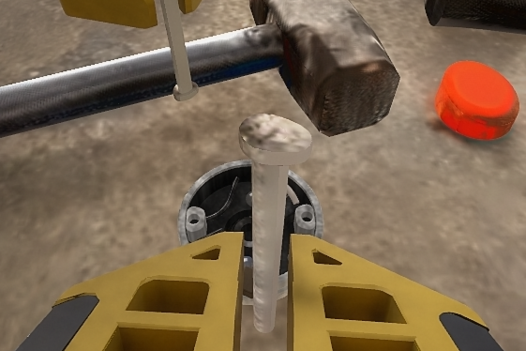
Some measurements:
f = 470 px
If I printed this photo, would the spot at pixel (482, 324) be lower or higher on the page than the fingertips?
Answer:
lower
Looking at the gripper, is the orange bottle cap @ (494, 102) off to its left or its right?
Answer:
right
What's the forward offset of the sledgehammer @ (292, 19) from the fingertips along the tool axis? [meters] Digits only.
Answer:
0.163
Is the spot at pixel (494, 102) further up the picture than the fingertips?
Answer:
yes
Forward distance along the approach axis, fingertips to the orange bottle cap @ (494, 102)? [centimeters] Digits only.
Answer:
14.3
